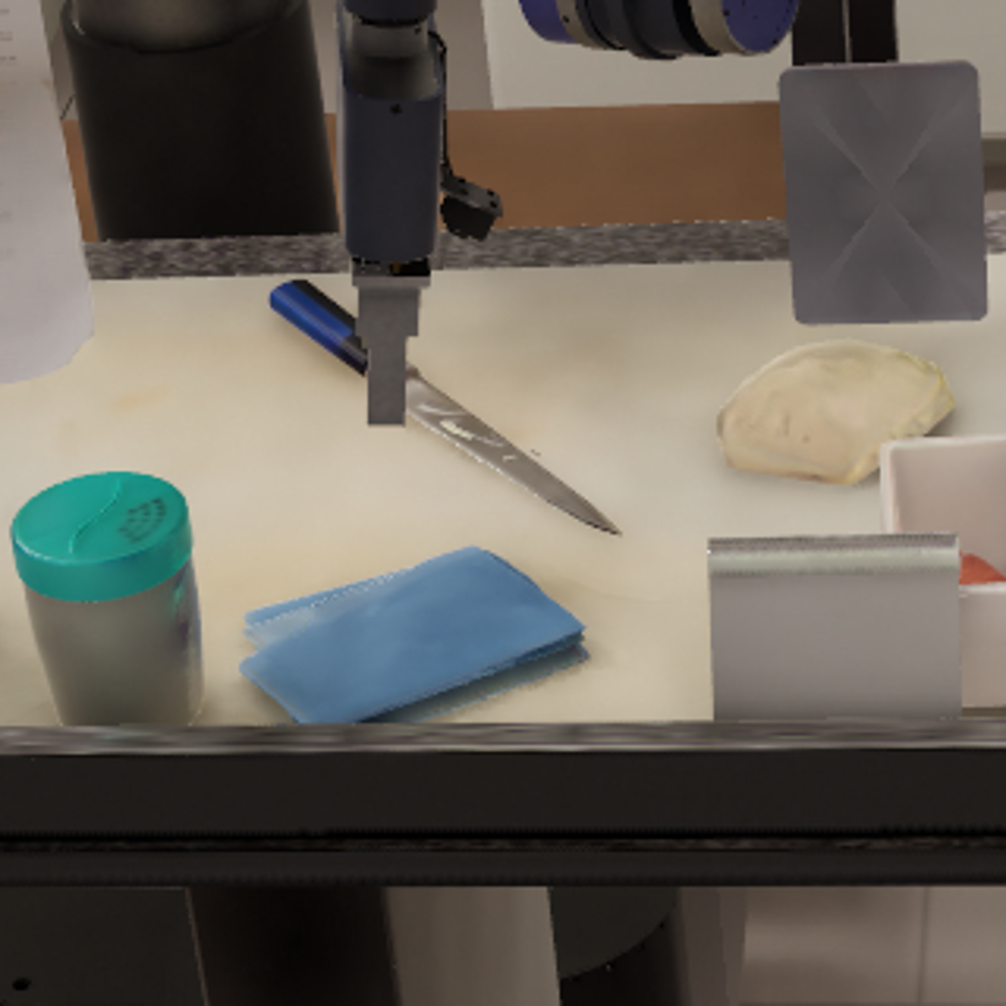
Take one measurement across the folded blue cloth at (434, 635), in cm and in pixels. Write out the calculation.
True size ≈ 15.5 cm
Endpoints: (260, 688), (555, 600)
Size in the image = √((555 - 260)² + (688 - 600)²) = 308 px
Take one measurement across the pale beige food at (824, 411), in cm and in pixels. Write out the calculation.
True size ≈ 12.2 cm
Endpoints: (720, 411), (948, 411)
Size in the image = 948 - 720 = 228 px
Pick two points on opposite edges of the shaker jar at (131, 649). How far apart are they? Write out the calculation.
True size ≈ 7.8 cm
Endpoints: (41, 663), (200, 639)
Size in the image = √((200 - 41)² + (663 - 639)²) = 161 px
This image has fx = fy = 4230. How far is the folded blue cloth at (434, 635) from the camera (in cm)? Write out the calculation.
Distance = focal length × true size / size in the image = 4230 × 15.5 / 308 = 212.9 cm
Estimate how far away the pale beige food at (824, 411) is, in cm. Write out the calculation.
Distance = focal length × true size / size in the image = 4230 × 12.2 / 228 = 226.3 cm
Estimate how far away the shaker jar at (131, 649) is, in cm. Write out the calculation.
Distance = focal length × true size / size in the image = 4230 × 7.8 / 161 = 204.9 cm
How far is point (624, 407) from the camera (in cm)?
229.3
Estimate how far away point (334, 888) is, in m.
2.030
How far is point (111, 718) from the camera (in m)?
2.049
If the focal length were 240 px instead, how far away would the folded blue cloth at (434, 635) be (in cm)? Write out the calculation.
Distance = focal length × true size / size in the image = 240 × 15.5 / 308 = 12.1 cm
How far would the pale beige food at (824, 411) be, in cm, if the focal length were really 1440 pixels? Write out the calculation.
Distance = focal length × true size / size in the image = 1440 × 12.2 / 228 = 77.1 cm
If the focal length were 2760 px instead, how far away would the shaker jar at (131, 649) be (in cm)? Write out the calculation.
Distance = focal length × true size / size in the image = 2760 × 7.8 / 161 = 133.7 cm
